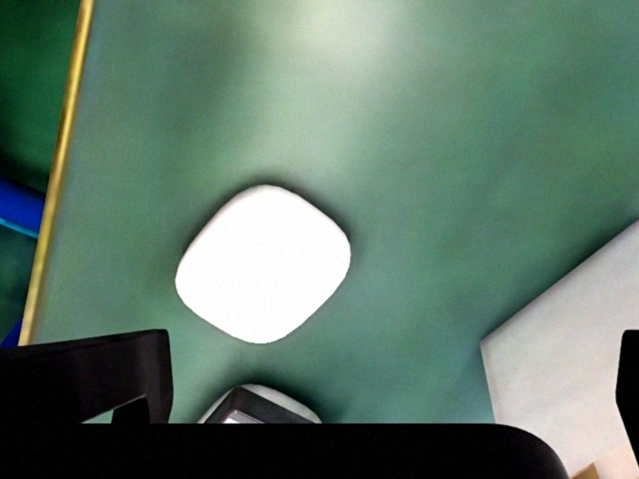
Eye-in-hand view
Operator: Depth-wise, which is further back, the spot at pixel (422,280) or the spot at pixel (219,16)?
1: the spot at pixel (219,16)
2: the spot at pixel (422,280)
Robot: 2: the spot at pixel (422,280)
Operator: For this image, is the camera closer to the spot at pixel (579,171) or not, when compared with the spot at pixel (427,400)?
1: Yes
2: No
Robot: 1: Yes
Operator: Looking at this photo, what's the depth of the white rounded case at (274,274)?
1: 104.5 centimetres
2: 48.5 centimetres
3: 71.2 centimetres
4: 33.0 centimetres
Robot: 4: 33.0 centimetres
